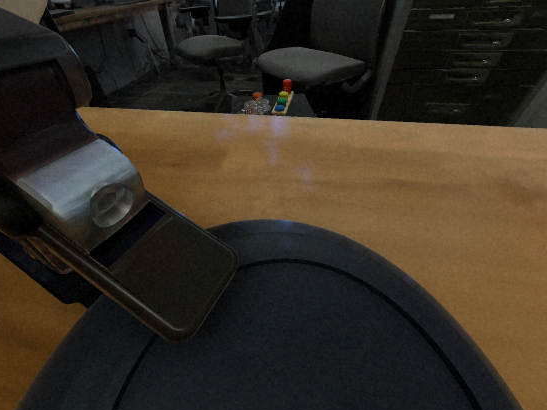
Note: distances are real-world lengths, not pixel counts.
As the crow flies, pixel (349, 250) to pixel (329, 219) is 11.6 cm.
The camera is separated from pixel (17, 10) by 10.7 cm.
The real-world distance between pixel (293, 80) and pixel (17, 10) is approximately 117.4 cm.
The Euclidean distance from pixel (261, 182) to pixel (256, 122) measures 12.8 cm.
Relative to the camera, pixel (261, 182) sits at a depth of 23.3 cm.
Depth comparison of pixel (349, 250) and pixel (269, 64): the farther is pixel (269, 64).
